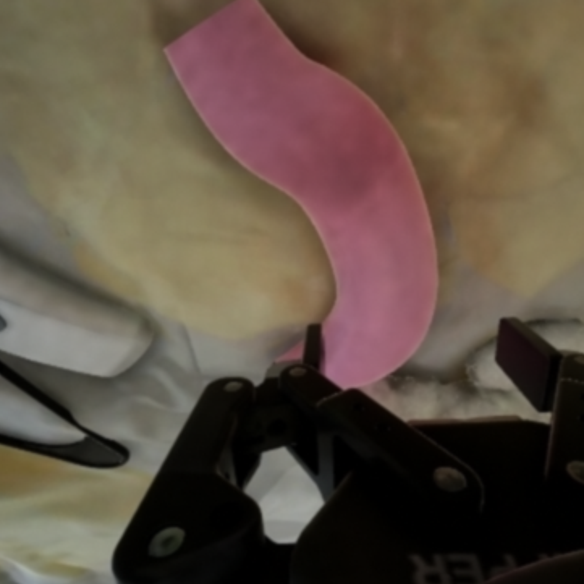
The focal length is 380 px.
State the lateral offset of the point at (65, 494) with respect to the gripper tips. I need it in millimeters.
270 millimeters left
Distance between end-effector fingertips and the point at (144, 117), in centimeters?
14.4 centimeters
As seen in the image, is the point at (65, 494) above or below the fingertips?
below
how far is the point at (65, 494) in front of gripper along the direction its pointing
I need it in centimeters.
11.4 centimeters
